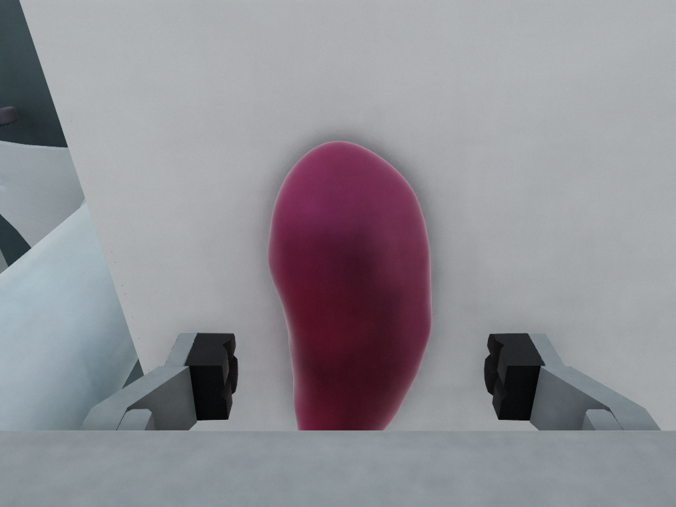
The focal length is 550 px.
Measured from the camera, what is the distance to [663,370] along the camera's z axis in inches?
7.88

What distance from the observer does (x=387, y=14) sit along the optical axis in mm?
149

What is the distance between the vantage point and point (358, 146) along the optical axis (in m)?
0.145

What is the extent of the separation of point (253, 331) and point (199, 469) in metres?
0.099

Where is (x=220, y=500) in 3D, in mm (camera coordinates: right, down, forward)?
(-19, 40, 90)

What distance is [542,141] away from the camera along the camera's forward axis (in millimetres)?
164

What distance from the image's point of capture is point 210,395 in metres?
0.141

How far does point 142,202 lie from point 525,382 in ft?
0.408

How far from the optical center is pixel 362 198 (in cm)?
13.4

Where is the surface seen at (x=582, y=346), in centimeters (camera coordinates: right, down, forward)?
(8.7, 3.3, 19.6)

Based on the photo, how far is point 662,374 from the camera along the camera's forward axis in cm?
20.1

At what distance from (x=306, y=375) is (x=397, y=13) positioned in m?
0.105

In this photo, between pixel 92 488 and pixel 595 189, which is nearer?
pixel 92 488

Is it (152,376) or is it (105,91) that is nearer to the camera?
(152,376)

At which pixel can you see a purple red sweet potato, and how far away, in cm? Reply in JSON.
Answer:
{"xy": [350, 375], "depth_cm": 15.3}

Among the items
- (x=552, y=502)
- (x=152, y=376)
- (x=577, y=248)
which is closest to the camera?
(x=552, y=502)

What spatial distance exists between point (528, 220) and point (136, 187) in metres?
0.124

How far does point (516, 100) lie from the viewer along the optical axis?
15.9 cm
